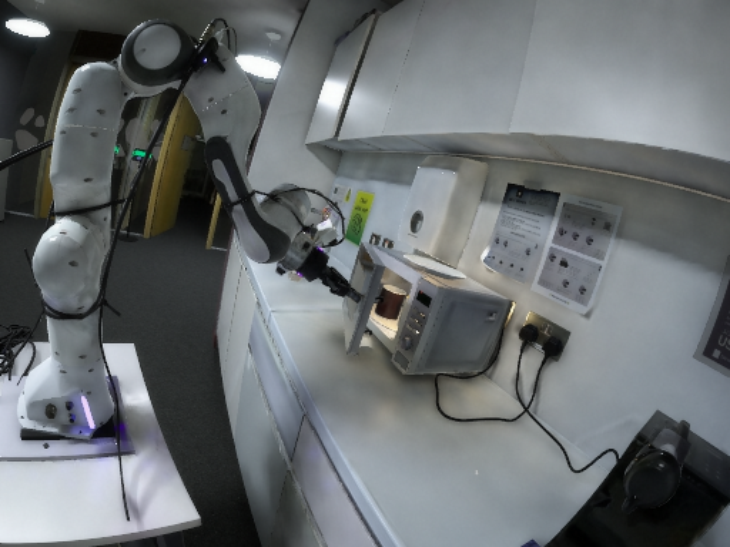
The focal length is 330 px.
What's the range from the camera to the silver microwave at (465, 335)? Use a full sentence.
The silver microwave at (465, 335) lies at roughly 83.8 cm from the camera.
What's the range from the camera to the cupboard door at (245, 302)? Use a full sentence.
The cupboard door at (245, 302) lies at roughly 133.3 cm from the camera.
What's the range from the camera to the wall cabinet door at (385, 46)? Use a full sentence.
The wall cabinet door at (385, 46) lies at roughly 125.4 cm from the camera.
